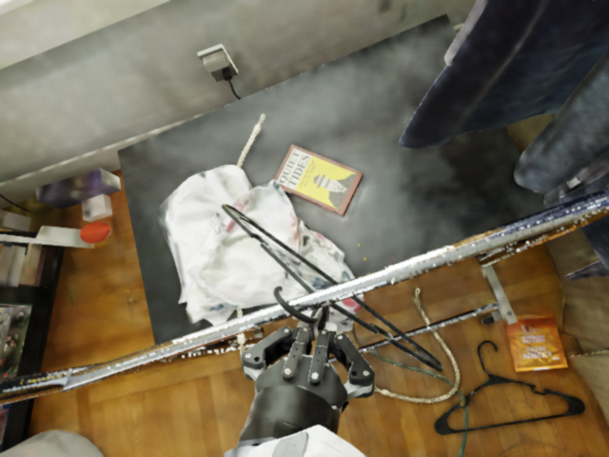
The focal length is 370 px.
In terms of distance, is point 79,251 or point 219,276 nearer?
point 219,276

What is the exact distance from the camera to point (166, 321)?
0.865 meters

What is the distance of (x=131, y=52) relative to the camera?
3.305 ft

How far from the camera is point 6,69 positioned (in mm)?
964

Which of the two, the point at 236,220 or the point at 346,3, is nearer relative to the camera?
the point at 236,220

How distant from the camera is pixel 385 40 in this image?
0.908 metres

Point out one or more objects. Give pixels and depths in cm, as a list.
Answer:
- rope [399, 396]: 113.5 cm
- orange snack packet [529, 334]: 108.8 cm
- metal clothes rack [534, 225]: 36.0 cm
- black hanger [234, 216]: 56.9 cm
- yellow book [321, 179]: 84.3 cm

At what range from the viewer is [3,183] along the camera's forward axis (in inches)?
56.67

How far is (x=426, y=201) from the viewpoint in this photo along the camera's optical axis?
31.74 inches

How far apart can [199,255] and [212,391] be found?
69.1 cm

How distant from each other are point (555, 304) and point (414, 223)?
64.9 centimetres

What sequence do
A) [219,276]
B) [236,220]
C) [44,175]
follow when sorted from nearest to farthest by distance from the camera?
[236,220] → [219,276] → [44,175]

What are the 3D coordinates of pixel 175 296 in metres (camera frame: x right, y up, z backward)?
(-0.302, -0.160, -0.874)

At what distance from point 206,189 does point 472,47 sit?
0.601 meters

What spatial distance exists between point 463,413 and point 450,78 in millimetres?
987

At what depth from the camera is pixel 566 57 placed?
1.651 feet

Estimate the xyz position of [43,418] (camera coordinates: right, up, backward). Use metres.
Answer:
(-0.955, -0.694, -1.362)

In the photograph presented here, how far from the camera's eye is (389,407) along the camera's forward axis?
114.6 centimetres
